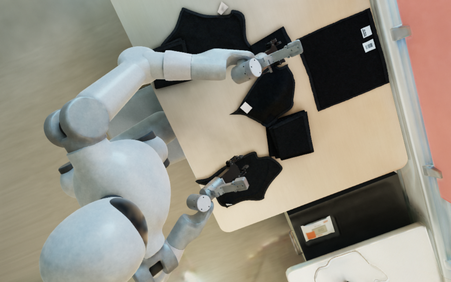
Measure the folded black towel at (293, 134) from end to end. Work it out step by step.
Actual size: about 15.3 cm
Edges: (273, 143), (309, 129)
Apparent size = sqrt((309 - 273)^2 + (143 - 129)^2) = 39 px
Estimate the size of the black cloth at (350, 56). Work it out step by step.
Actual size: about 31.0 cm
Edges: (307, 74), (380, 45)
Apparent size = sqrt((380 - 307)^2 + (74 - 45)^2) = 79 px
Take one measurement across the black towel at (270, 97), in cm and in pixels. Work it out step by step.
Actual size: about 24.8 cm
Edges: (253, 120), (291, 71)
Apparent size = sqrt((291 - 253)^2 + (120 - 71)^2) = 62 px
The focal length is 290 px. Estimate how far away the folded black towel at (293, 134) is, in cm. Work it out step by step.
Distance from the camera = focal length * actual size / apparent size = 290 * 15.3 / 39 = 113.8 cm
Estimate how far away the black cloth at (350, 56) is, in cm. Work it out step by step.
Distance from the camera = focal length * actual size / apparent size = 290 * 31.0 / 79 = 113.8 cm
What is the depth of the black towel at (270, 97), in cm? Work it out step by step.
Distance from the camera = focal length * actual size / apparent size = 290 * 24.8 / 62 = 116.0 cm
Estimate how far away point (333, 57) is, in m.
1.163
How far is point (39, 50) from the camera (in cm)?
180.9
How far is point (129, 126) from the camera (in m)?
1.671
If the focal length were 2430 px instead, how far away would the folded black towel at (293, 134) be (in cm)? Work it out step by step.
Distance from the camera = focal length * actual size / apparent size = 2430 * 15.3 / 39 = 953.3 cm
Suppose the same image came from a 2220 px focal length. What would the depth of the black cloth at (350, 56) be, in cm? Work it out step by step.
Distance from the camera = focal length * actual size / apparent size = 2220 * 31.0 / 79 = 871.1 cm
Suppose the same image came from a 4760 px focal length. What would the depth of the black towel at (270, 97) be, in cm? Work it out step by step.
Distance from the camera = focal length * actual size / apparent size = 4760 * 24.8 / 62 = 1904.0 cm
